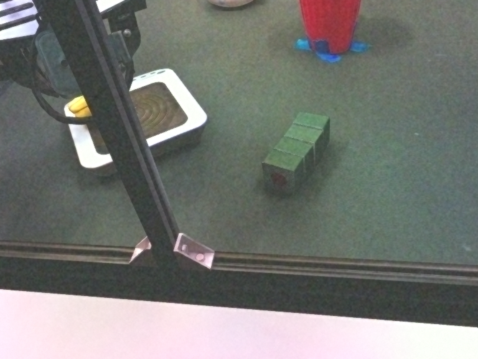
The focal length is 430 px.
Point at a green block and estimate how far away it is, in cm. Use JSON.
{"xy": [315, 122], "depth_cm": 47.1}
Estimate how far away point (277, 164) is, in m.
0.431
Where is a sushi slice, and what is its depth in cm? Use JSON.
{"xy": [292, 133], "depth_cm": 46.4}
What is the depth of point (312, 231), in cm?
41.4
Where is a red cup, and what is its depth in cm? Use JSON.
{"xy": [328, 32], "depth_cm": 60.7}
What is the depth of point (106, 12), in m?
0.368
